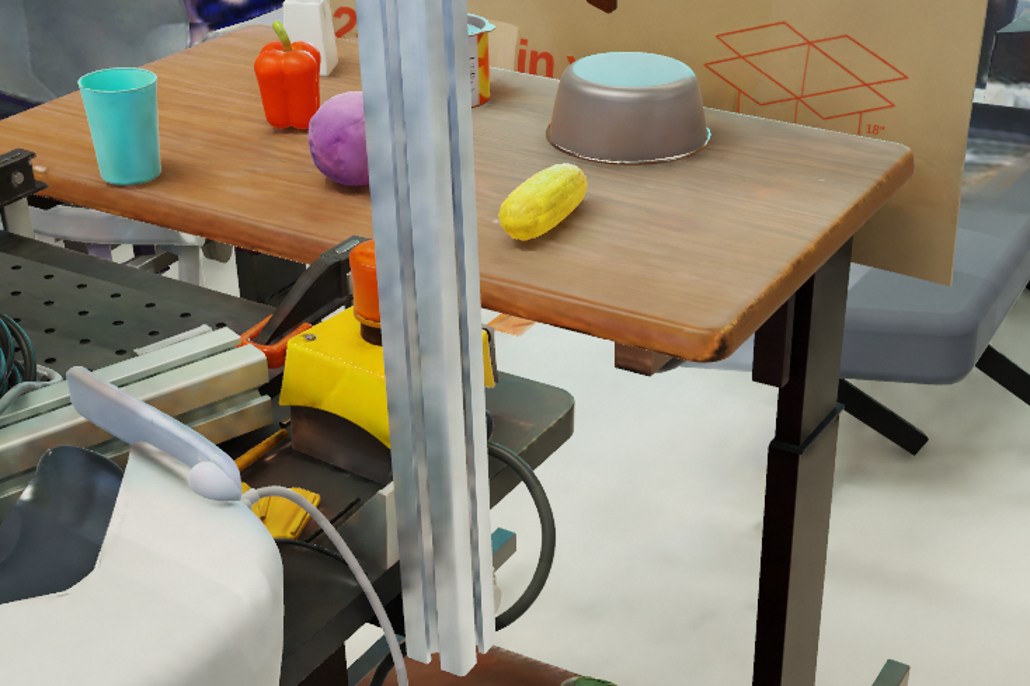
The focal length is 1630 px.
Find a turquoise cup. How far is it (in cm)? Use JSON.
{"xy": [103, 96], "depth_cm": 103.1}
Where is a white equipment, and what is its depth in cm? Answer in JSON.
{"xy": [104, 661], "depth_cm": 54.9}
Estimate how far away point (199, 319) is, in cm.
90.3
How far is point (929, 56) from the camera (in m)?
1.175
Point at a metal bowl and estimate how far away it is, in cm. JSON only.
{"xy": [604, 93], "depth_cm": 110.9}
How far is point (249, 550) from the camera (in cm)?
60.7
